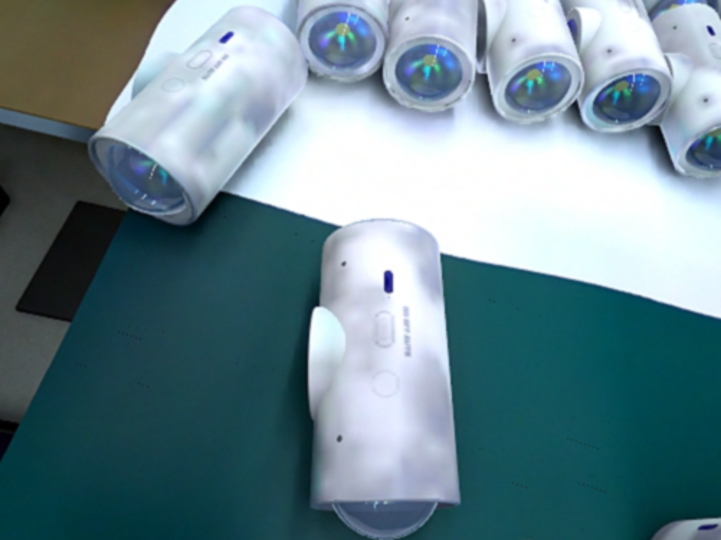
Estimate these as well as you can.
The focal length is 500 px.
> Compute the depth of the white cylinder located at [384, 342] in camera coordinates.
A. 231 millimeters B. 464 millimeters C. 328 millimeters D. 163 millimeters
D.
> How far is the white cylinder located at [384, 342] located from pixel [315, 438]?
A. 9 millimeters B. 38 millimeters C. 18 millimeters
B.
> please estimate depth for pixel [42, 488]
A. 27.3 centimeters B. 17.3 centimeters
B.
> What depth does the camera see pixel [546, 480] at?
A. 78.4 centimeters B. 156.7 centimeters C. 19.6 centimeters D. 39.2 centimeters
C.
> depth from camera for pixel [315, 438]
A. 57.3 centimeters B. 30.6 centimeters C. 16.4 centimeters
C.
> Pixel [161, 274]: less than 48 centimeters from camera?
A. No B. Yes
B.
